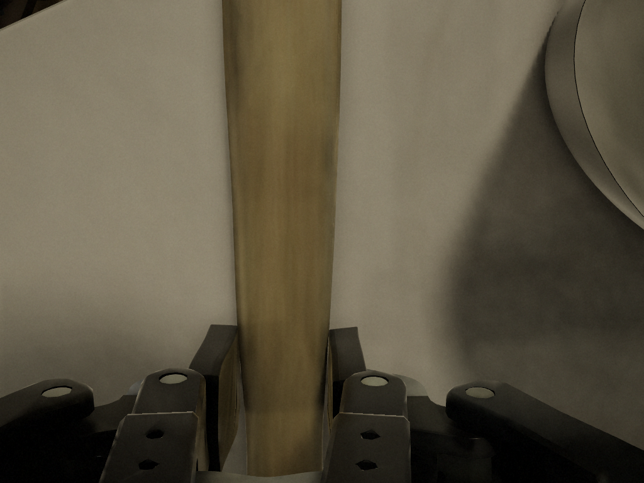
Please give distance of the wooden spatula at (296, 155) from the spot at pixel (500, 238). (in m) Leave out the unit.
0.075
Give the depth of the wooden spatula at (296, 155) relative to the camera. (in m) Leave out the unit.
0.168
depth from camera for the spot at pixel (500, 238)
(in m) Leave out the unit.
0.212
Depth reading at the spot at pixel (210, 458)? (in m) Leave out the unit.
0.148
